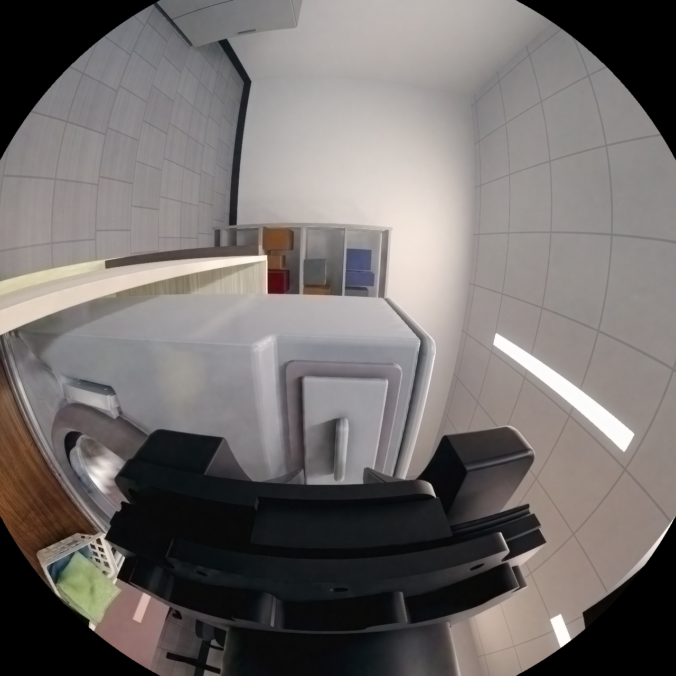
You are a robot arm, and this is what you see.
Q1. Taking depth into account, what's the distance between the spot at x=600, y=354 and the spot at x=127, y=353? A rough figure will do.
A1. 197 cm

Q2. Taking depth into account, what's the distance between the spot at x=354, y=388 and the spot at x=378, y=476? A rough figure will do.
A2. 5 cm

Q3. Taking depth into account, what's the distance between the spot at x=579, y=369 and the spot at x=345, y=401? A rough figure will do.
A3. 193 cm

Q4. What's the distance to the spot at x=127, y=353 from the camera position? A rough figure will do.
A4. 13 cm

Q5. Please tell me the depth of the spot at x=354, y=388 as seen from the camera. A rough figure will do.
A5. 15 cm

